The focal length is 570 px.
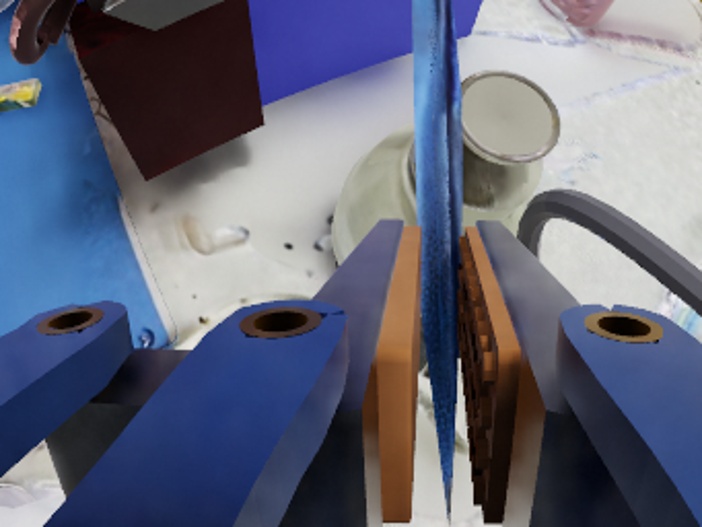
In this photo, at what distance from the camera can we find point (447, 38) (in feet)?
0.342

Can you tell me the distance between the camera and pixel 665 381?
0.095 feet

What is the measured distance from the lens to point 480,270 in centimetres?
7.1

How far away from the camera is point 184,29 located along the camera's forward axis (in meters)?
0.164

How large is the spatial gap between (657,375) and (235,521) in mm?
25

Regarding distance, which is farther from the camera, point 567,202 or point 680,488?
point 567,202

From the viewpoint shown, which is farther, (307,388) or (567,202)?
(567,202)

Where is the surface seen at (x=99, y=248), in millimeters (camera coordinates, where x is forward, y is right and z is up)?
(241, -114, 9)

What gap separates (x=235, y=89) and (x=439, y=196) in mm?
130

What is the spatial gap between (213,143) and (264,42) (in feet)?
0.153

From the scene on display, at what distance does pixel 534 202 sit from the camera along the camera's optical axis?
0.151 metres

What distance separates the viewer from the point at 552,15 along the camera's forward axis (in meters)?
0.293

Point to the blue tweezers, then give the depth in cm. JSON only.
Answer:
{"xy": [439, 227], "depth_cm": 10.2}

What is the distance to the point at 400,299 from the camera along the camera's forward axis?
6.1 centimetres

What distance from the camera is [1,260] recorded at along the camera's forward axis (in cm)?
23.8

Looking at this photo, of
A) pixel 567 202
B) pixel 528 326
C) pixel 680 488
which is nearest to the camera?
pixel 680 488

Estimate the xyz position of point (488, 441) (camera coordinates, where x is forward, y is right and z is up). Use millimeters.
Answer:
(52, 13, -17)

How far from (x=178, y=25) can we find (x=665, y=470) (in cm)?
17.7
